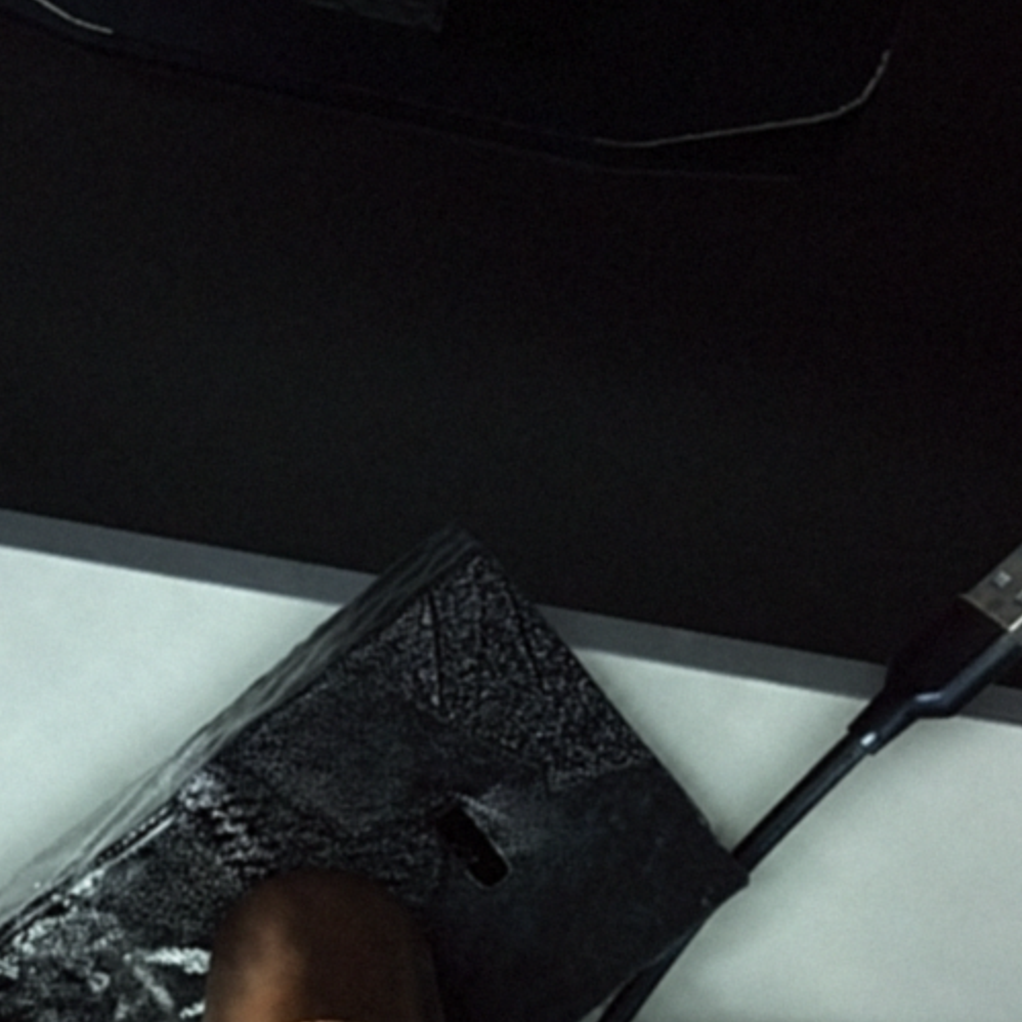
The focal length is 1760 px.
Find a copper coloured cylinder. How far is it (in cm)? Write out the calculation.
Location: (336, 916)
Edges: (204, 999), (437, 987)
Apparent size = sqrt((437 - 204)^2 + (999 - 987)^2) = 233 px
Real size: about 3.1 cm
Depth = focal length * real size / apparent size = 1760 * 3.1 / 233 = 23.4 cm
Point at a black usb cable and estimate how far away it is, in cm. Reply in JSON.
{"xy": [918, 687], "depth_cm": 27.6}
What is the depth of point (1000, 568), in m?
0.28
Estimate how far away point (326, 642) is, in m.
0.27
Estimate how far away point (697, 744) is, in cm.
28.7
